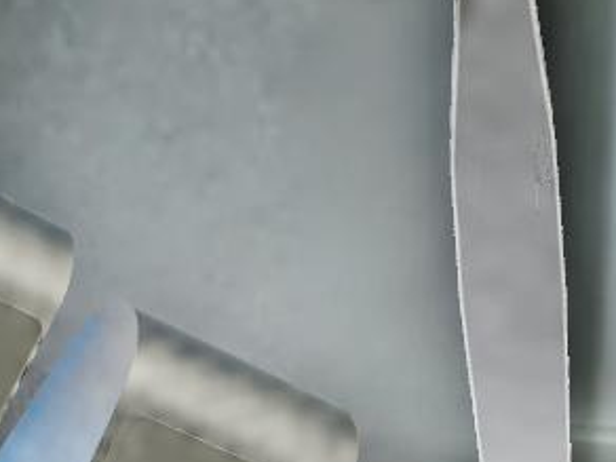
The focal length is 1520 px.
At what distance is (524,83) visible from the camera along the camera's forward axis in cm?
12.8

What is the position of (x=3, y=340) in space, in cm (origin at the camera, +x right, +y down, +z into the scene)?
(-2.2, 0.8, 11.3)

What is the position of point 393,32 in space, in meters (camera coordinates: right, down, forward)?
(0.008, -0.018, 0.137)

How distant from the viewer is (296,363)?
159 millimetres

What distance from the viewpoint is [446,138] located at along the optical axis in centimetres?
14.3

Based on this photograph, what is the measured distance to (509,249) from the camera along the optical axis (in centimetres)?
13.8

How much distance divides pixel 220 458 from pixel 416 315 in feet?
0.134

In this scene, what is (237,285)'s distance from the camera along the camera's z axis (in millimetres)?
154

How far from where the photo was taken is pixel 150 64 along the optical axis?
0.462 ft

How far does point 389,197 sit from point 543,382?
0.024 meters

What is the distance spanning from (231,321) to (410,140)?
28 mm

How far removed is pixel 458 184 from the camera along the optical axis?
134 millimetres

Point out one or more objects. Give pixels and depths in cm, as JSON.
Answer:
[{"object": "curved tweezers", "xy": [492, 144], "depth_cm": 13.2}]

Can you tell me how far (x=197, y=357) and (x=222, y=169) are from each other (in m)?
0.029

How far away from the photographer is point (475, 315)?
144 mm
